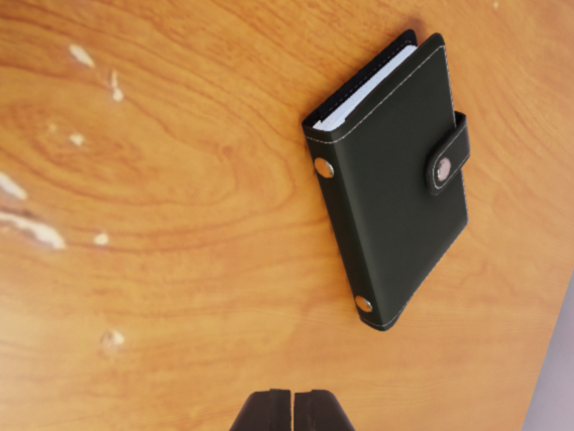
Q1. teleop check: sideways distance from claw to the black card holder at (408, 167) (centimetres)? Tell me briefly.
A1. Estimate: 4.7 centimetres to the right.

Q2. Is point (463, 139) right of the gripper or left of it? Tell me briefly.
A2. Should be right.

Q3. What is the current distance between the fingertips and point (314, 60) (centimetres)? Tell me briefly.
A3. About 14.6 centimetres from point (314, 60).

Q4. Given the gripper's current pointing direction, how far ahead of the fingertips is the black card holder (centimetres)? Tell me briefly.
A4. The black card holder: 15.7 centimetres.

